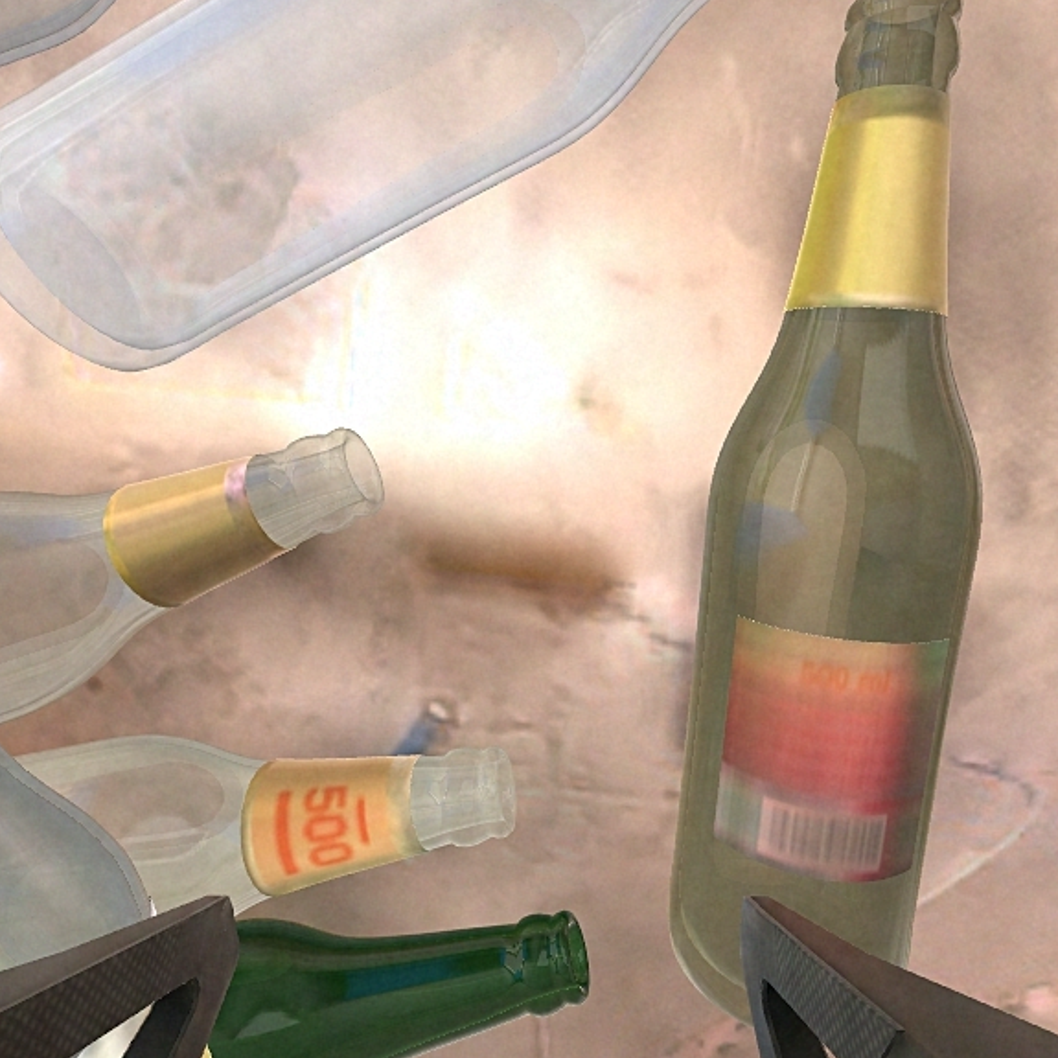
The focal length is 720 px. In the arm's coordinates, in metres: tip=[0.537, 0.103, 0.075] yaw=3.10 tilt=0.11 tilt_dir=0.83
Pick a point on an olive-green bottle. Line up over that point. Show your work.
Olive-green bottle: pixel (838, 633)
Where the gripper would land: (547, 671)
Offset right in the picture ≈ 0.076 m
Offset up in the picture ≈ 0.039 m
Picture right, in the arm's axes = (cos(yaw), sin(yaw)) = (cos(3.10), sin(3.10)) = (-0.999, 0.042)
Picture up, in the arm's axes = (-sin(yaw), cos(yaw)) = (-0.042, -0.999)
Move = offset right · picture right + offset up · picture up = 0.076 · (-0.999, 0.042) + 0.039 · (-0.042, -0.999) = (-0.078, -0.036) m
Target = tip + move = (0.537, 0.103) + (-0.078, -0.036) = (0.459, 0.067) m
Length of the move = √((-0.078)² + (-0.036)²) = 0.086 m
Lined up before the move (within 0.02 m)? 0.086 ≥ 0.02, so no
